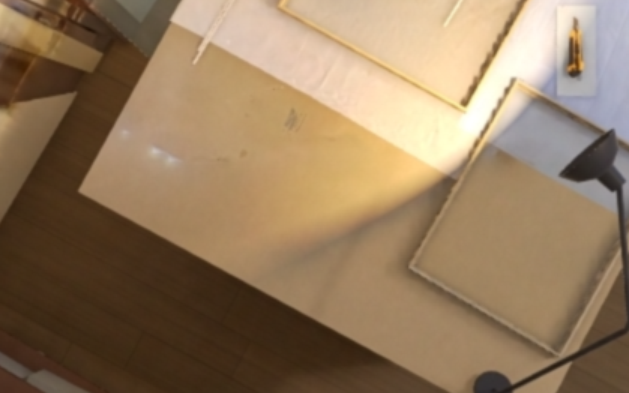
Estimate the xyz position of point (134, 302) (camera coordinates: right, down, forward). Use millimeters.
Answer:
(-671, 393, 3037)

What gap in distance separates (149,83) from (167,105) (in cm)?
8.1

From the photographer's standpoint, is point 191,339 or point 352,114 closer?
point 352,114

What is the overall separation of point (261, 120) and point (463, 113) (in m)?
0.550

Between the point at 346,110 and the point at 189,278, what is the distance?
1.099 metres

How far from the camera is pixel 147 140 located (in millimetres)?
2244

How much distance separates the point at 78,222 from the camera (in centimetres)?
305.3

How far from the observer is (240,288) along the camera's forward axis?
305.7 centimetres

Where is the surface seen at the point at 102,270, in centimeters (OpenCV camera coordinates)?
(-79.1, 27.7, 304.2)

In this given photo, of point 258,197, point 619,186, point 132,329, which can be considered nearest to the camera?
point 619,186

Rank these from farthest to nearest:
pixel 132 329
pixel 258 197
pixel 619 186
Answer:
pixel 132 329 > pixel 258 197 > pixel 619 186

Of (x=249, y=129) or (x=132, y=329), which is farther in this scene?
(x=132, y=329)

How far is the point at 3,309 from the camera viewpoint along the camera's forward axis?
3016mm

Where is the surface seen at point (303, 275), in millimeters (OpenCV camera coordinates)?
(-30, 213, 2230)

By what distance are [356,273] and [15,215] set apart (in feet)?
4.869

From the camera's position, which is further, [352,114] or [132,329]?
[132,329]

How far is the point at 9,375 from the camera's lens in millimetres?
2482

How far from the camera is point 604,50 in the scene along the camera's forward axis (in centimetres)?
231.2

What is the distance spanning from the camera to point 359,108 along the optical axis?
2.272 m

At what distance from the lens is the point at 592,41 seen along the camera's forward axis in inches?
90.87

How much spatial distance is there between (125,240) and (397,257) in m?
1.233

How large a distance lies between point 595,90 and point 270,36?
2.947 feet

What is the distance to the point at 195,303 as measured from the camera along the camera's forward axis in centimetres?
304.6
